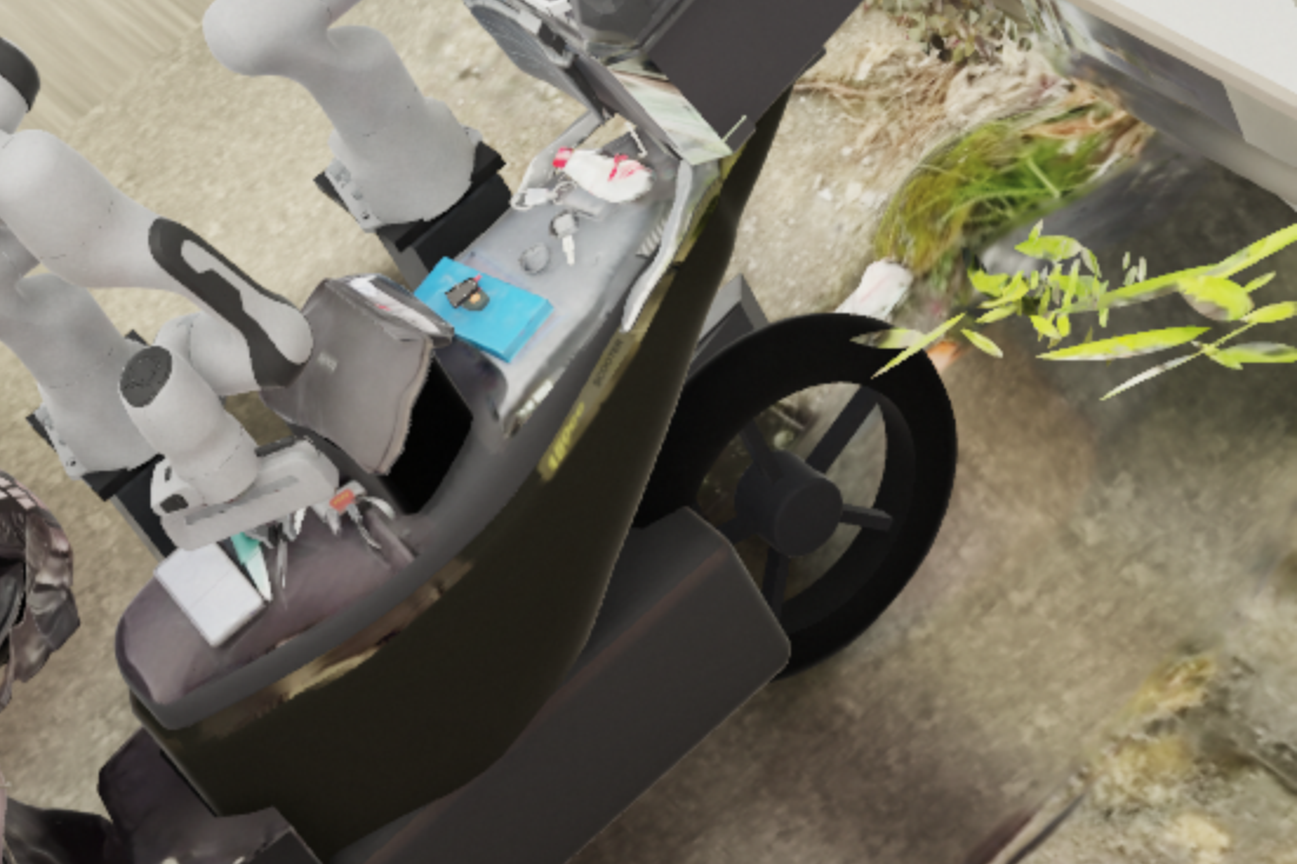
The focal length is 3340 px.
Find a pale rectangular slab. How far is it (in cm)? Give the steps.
Pixel: (217, 615)
Edges: (183, 609), (235, 567)
Size in pixels = √((235 − 183)² + (609 − 567)²) = 67 px
Actual size ≈ 7.5 cm
Depth = focal length × actual size ÷ size in pixels = 3340 × 7.5 ÷ 67 = 373.9 cm
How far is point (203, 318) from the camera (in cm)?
362.5
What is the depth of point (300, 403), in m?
3.728
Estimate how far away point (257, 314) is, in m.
3.565
